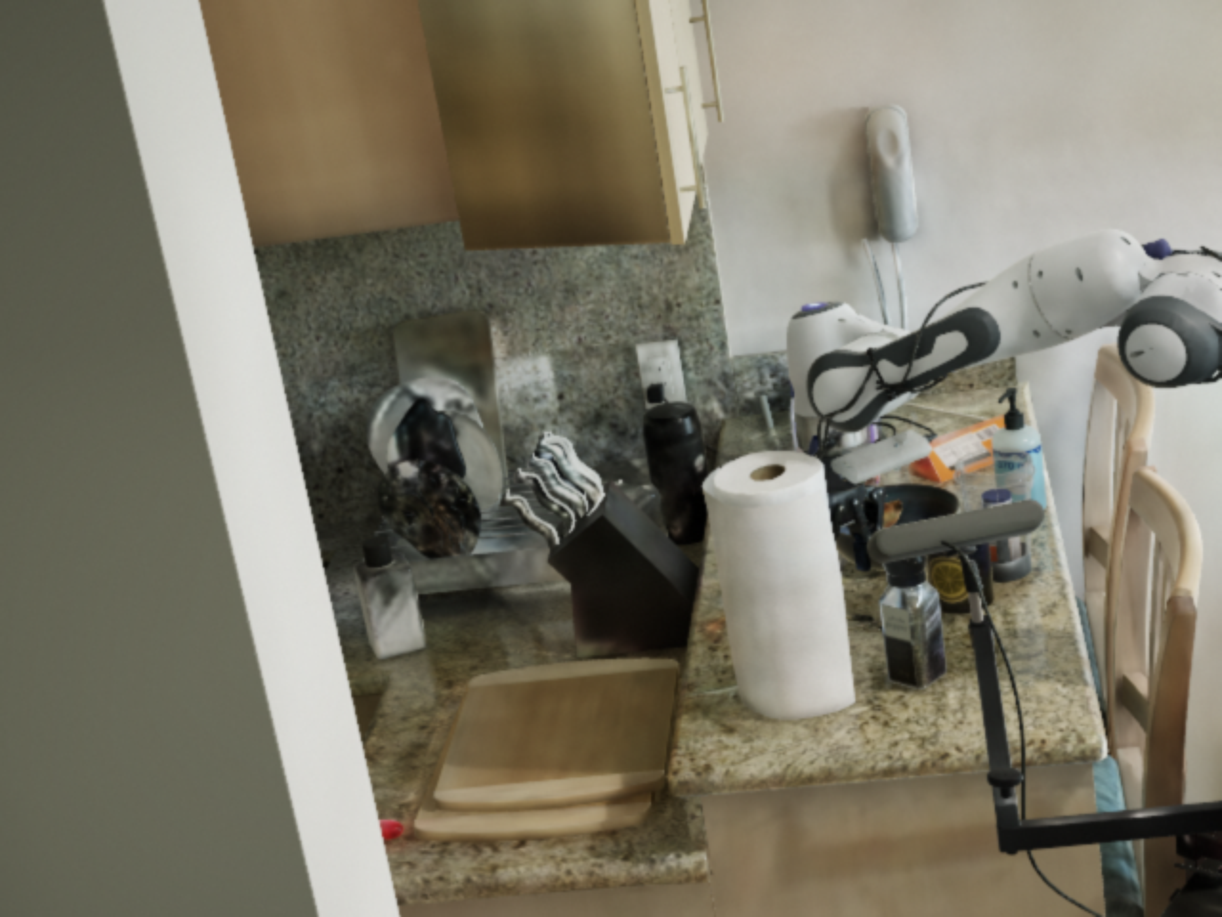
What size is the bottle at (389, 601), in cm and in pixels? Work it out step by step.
Actual size ≈ 13.5 cm
Edges: (382, 567), (400, 653)
Size in pixels = √((400 - 382)² + (653 - 567)²) = 88 px
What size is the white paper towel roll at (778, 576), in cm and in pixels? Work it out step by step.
Actual size ≈ 32.2 cm
Edges: (759, 453), (802, 718)
Size in pixels = √((802 - 759)² + (718 - 453)²) = 268 px
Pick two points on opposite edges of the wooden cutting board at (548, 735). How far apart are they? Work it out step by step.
Actual size ≈ 29.5 cm
Edges: (451, 742), (672, 728)
Size in pixels = √((672 - 451)² + (742 - 728)²) = 221 px
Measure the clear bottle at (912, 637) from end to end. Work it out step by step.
Actual size ≈ 12.7 cm
Edges: (907, 588), (919, 689)
Size in pixels = √((919 - 907)² + (689 - 588)²) = 102 px
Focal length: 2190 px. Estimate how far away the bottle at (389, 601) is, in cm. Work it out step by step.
Depth = focal length × actual size / size in pixels = 2190 × 13.5 / 88 = 336.0 cm
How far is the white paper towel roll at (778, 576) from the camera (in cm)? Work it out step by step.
Depth = focal length × actual size / size in pixels = 2190 × 32.2 / 268 = 263.1 cm
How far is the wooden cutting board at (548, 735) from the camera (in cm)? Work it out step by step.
Depth = focal length × actual size / size in pixels = 2190 × 29.5 / 221 = 292.3 cm
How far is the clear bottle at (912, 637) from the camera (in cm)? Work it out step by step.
Depth = focal length × actual size / size in pixels = 2190 × 12.7 / 102 = 272.7 cm
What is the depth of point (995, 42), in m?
3.380
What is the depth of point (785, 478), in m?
2.577
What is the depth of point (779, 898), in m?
2.616
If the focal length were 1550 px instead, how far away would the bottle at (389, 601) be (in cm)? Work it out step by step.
Depth = focal length × actual size / size in pixels = 1550 × 13.5 / 88 = 237.8 cm
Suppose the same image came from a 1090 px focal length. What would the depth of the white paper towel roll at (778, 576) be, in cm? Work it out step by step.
Depth = focal length × actual size / size in pixels = 1090 × 32.2 / 268 = 131.0 cm
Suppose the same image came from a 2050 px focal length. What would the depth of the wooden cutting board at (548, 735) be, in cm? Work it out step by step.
Depth = focal length × actual size / size in pixels = 2050 × 29.5 / 221 = 273.6 cm
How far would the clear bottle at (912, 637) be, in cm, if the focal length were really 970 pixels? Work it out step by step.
Depth = focal length × actual size / size in pixels = 970 × 12.7 / 102 = 120.8 cm
